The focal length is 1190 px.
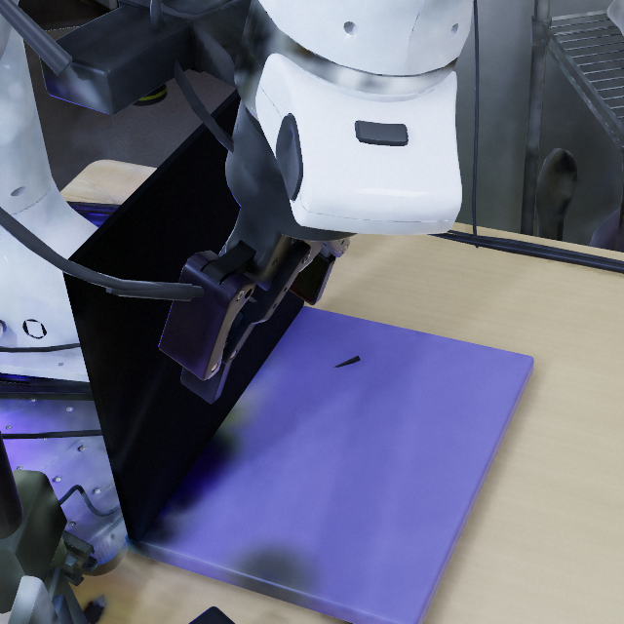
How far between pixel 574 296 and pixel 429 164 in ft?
2.581

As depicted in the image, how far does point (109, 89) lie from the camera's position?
47.9 centimetres

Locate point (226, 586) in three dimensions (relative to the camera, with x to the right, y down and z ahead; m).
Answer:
(-0.068, 0.217, 0.944)

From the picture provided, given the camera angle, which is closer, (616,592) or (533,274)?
(616,592)

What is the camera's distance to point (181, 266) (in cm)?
93.3

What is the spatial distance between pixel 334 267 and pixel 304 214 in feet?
2.730

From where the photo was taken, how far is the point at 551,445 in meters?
1.044

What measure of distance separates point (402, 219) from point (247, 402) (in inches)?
25.67

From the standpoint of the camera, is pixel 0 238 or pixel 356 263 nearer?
pixel 0 238

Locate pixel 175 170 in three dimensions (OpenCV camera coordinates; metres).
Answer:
(-0.102, -0.106, 0.894)

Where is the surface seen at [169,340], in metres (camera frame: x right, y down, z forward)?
(-0.065, 0.013, 0.544)

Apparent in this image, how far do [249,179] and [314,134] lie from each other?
0.077 m

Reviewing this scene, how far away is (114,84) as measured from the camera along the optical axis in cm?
47.9

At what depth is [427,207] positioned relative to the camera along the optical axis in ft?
1.467

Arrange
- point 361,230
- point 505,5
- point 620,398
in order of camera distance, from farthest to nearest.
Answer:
point 505,5 → point 620,398 → point 361,230

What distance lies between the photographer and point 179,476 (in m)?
1.002

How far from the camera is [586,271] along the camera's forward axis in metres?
1.239

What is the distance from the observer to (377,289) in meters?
1.238

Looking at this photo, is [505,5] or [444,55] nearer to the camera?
[444,55]

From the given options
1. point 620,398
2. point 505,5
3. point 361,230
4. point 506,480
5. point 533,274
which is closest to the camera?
point 361,230

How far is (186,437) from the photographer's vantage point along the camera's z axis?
3.280ft

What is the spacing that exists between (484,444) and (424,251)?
321 millimetres

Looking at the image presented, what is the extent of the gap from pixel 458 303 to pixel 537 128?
773mm
